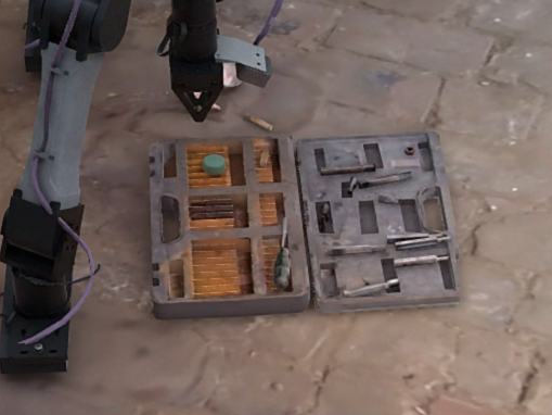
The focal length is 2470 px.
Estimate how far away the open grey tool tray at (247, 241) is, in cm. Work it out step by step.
Actual span ≈ 19.5 cm
Edge pixels: (151, 230), (302, 223)
Apparent span = √((302 − 151)² + (230 − 223)²) = 151 px
Depth = focal length × actual span / apparent span = 2470 × 19.5 / 151 = 319.0 cm
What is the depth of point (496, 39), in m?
3.568
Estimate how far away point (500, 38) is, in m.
3.570
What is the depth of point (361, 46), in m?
3.544
